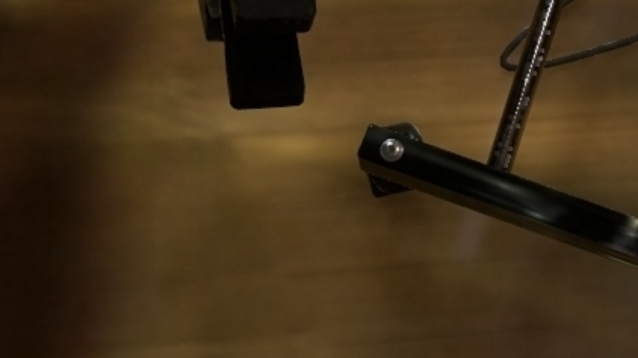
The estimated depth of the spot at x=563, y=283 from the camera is 110.4 centimetres.
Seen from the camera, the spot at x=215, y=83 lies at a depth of 114.5 centimetres.
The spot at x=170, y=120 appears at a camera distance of 113.5 centimetres.
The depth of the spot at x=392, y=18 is 116.6 centimetres.
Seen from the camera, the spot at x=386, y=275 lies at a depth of 110.2 centimetres.
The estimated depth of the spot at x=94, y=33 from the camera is 115.5 centimetres.
